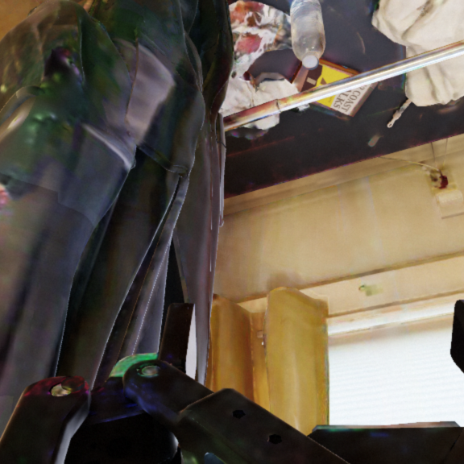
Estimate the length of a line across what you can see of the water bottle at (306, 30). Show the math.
Real size ≈ 6.3 cm
Endpoints: (291, 31), (323, 29)
Size in the image = √((323 - 291)² + (31 - 29)²) = 32 px
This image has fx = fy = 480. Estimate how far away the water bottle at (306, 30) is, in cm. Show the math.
Distance from the camera = focal length × real size / size in the image = 480 × 6.3 / 32 = 94.5 cm
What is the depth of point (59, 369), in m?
0.335
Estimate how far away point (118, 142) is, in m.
0.459
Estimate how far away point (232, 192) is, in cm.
145.4
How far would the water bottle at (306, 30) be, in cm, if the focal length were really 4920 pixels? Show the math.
Distance from the camera = focal length × real size / size in the image = 4920 × 6.3 / 32 = 968.6 cm
